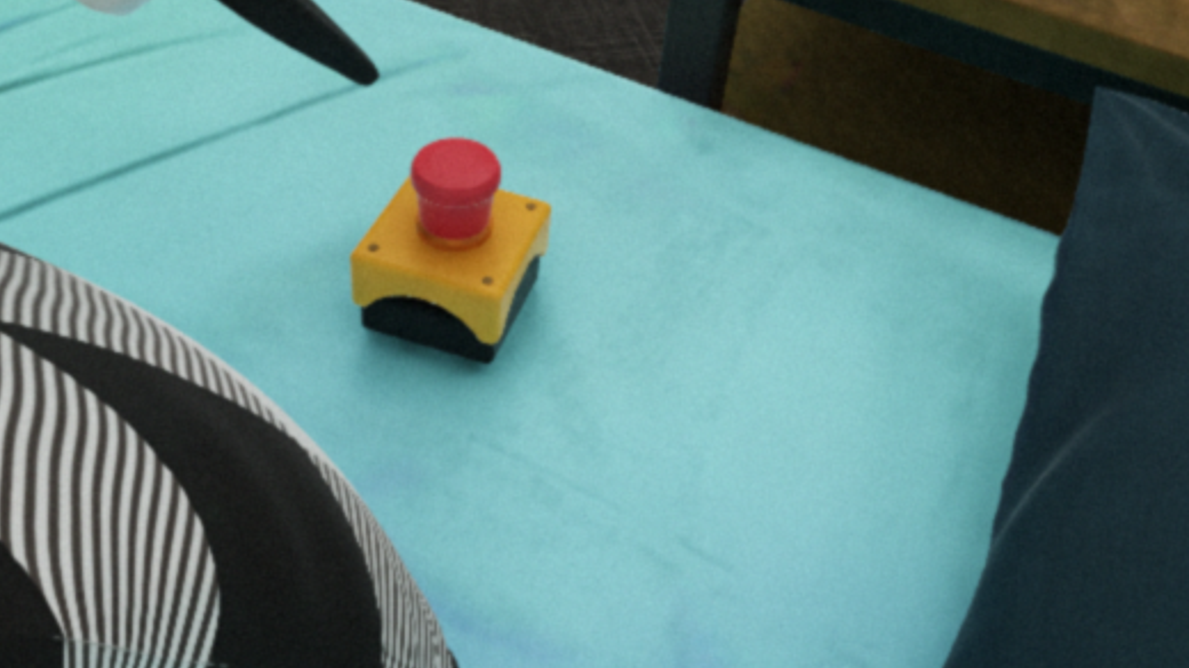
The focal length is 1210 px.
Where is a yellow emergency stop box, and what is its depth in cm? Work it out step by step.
Position in the image: (467, 248)
Opposite edges: (380, 212), (528, 292)
Span in pixels = √((528 - 380)² + (292 - 212)²) = 168 px
Actual span ≈ 8.4 cm
Distance = focal length · actual span / span in pixels = 1210 · 8.4 / 168 = 60.5 cm
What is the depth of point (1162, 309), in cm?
52.7
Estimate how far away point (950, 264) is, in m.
0.699
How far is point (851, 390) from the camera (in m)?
0.616
